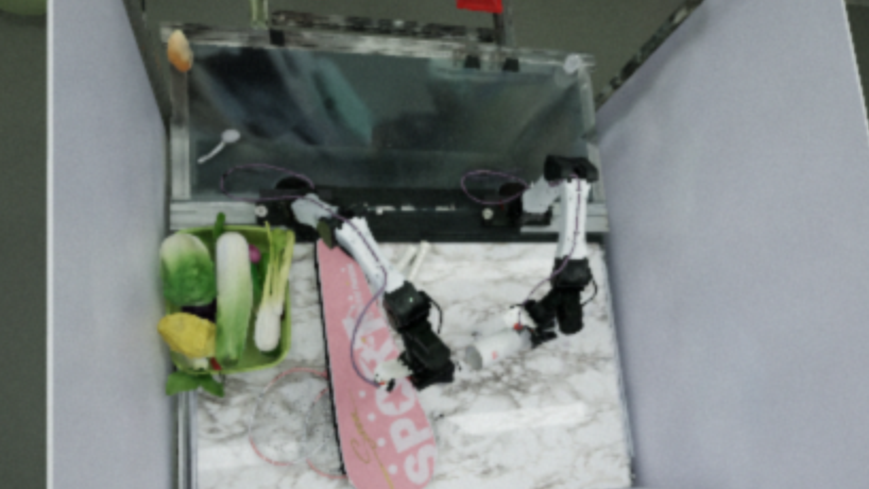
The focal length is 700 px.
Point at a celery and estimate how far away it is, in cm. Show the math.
Location: (268, 330)
Opposite edges: (267, 350), (280, 230)
Apparent size = sqrt((280 - 267)^2 + (350 - 230)^2) = 121 px
Actual size: about 30.4 cm
Depth = focal length * actual size / apparent size = 700 * 30.4 / 121 = 175.9 cm
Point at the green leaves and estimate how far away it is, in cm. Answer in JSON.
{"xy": [205, 381], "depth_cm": 160.3}
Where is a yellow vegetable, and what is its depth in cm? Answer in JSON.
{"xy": [181, 339], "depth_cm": 154.1}
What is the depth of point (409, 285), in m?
1.417
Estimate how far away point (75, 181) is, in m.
0.938
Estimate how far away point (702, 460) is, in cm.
168.4
